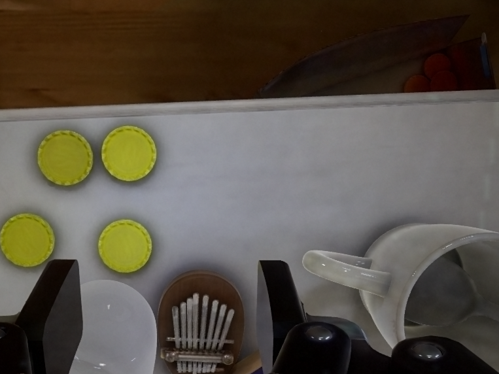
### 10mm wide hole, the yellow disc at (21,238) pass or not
no

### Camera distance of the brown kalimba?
378mm

